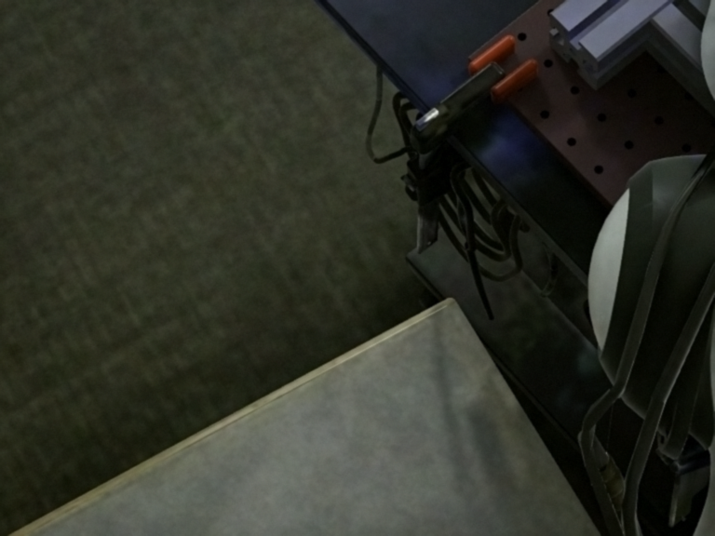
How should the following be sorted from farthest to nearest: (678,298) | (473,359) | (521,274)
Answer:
(521,274), (473,359), (678,298)

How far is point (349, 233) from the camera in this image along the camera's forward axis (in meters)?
2.29

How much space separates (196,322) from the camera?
2263 millimetres

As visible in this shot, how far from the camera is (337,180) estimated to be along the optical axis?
7.580ft

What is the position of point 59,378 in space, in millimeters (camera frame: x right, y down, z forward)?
(-285, 105, 2250)

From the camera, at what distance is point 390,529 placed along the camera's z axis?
171.5cm

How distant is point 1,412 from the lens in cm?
224.1

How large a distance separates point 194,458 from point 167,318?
1.751ft

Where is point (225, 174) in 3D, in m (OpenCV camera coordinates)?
(-0.130, -0.092, 2.320)

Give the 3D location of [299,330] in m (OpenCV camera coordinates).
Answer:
(-0.056, 0.060, 2.254)

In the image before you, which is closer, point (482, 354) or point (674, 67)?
point (674, 67)

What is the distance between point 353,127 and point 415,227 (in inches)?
4.93

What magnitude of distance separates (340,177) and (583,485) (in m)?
0.39

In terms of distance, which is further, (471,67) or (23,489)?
(23,489)

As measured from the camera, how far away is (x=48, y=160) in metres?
2.34

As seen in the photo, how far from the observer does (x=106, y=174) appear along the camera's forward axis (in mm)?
2328

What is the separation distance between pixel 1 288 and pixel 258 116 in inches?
11.98

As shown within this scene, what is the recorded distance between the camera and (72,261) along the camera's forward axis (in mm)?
2295

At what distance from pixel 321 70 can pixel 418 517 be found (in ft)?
2.45

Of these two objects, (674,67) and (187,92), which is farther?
(187,92)

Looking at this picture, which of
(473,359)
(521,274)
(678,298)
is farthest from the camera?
(521,274)

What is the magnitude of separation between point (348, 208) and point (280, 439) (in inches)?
23.01

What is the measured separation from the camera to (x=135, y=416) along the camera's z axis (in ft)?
7.32
